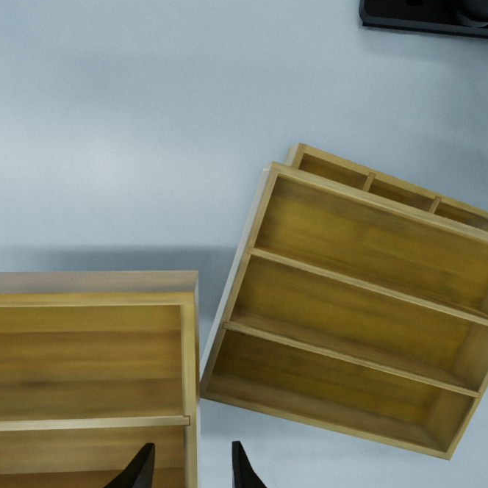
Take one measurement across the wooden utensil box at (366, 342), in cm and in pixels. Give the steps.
Real span: about 21.1 cm
Opposite edges: (337, 432), (411, 206)
Apparent span = sqrt((411 - 337)^2 + (432 - 206)^2) = 238 px
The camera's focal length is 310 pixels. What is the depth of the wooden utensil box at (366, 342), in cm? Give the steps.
Depth = focal length * real span / apparent span = 310 * 21.1 / 238 = 27.5 cm
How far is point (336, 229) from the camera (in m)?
0.280
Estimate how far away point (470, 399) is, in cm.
28.2
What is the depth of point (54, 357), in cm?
19.1
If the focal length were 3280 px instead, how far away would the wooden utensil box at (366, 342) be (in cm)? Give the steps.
Depth = focal length * real span / apparent span = 3280 * 21.1 / 238 = 290.8 cm
